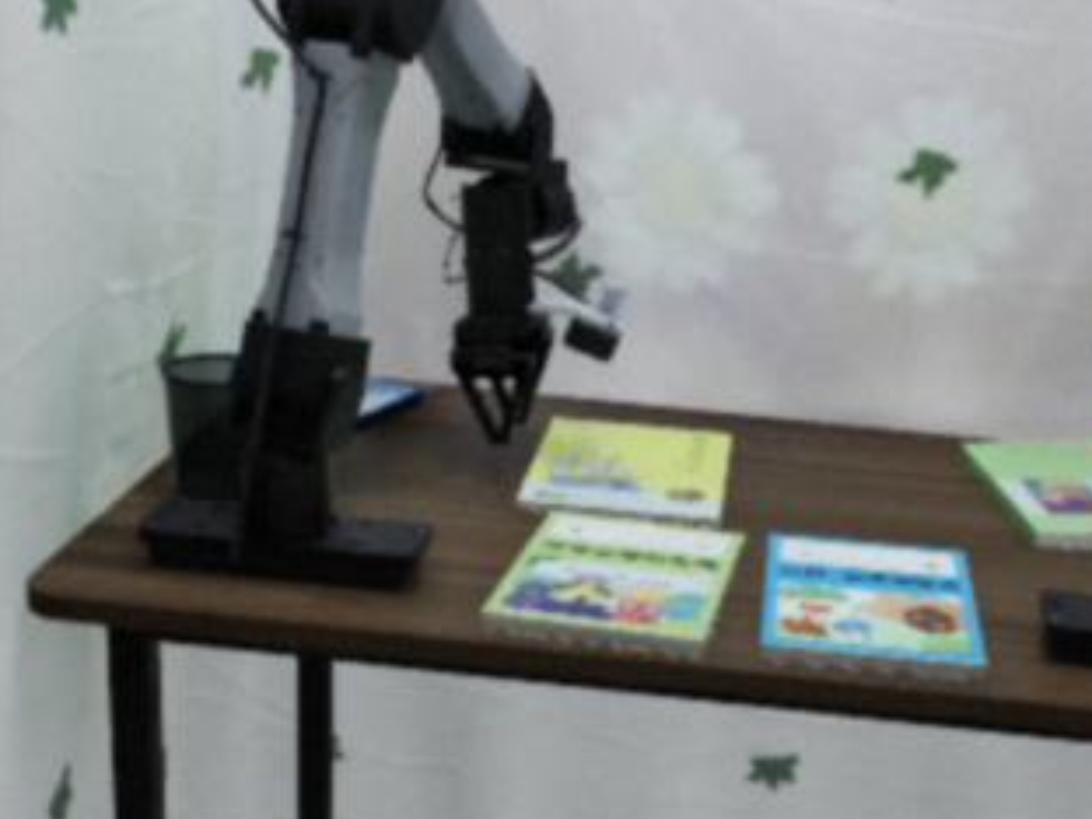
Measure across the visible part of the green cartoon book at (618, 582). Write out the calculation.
Actual size: about 15.5 cm
Edges: (511, 568), (723, 597)
Apparent size = sqrt((723 - 511)^2 + (597 - 568)^2) = 214 px
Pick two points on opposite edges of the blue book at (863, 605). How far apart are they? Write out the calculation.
Actual size: about 15.2 cm
Edges: (763, 596), (976, 617)
Apparent size = sqrt((976 - 763)^2 + (617 - 596)^2) = 214 px
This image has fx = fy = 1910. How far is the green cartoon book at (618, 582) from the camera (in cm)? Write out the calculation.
Depth = focal length * actual size / apparent size = 1910 * 15.5 / 214 = 138.3 cm
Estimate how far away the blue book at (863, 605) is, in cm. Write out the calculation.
Depth = focal length * actual size / apparent size = 1910 * 15.2 / 214 = 135.7 cm
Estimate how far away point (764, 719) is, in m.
1.951
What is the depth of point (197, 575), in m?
1.348
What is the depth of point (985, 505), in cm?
162.7
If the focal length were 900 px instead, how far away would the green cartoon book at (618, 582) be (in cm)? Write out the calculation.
Depth = focal length * actual size / apparent size = 900 * 15.5 / 214 = 65.2 cm
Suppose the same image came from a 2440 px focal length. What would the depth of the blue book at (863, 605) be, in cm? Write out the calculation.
Depth = focal length * actual size / apparent size = 2440 * 15.2 / 214 = 173.3 cm
